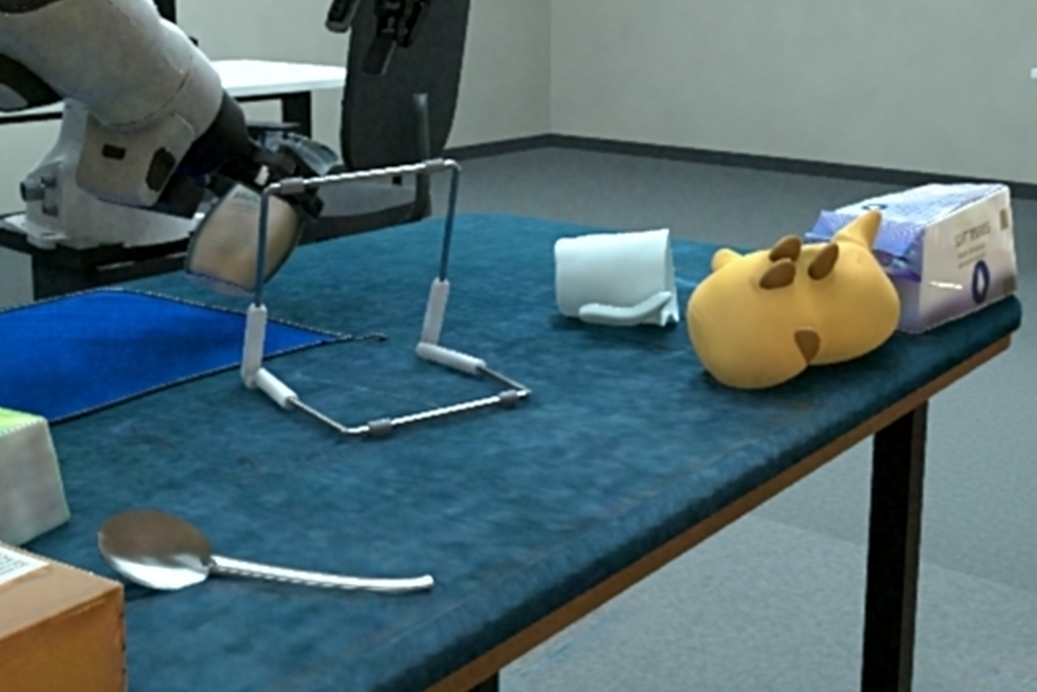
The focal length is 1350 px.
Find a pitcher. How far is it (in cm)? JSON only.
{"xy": [589, 287], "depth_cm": 114.5}
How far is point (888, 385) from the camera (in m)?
1.03
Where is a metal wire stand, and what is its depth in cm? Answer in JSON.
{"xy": [257, 324], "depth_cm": 95.0}
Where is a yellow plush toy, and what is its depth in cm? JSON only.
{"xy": [792, 283], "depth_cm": 98.6}
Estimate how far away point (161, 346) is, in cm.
107.2
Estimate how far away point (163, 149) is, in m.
0.98
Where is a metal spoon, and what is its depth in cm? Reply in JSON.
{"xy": [148, 534], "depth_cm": 67.5}
